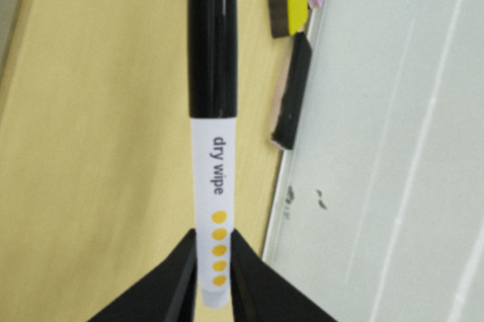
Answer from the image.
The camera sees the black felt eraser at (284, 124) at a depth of 273 millimeters.
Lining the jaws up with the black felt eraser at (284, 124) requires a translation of 78 millimeters to the right and 3 millimeters up.
